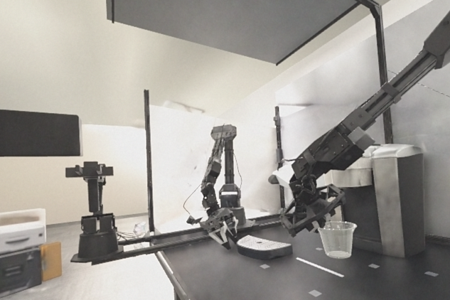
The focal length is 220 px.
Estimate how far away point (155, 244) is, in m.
0.887
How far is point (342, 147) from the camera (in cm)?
33.5
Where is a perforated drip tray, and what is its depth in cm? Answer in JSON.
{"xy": [252, 254], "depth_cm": 64.1}
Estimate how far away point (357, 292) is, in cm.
43.2
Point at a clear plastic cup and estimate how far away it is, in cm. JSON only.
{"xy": [339, 247], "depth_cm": 51.0}
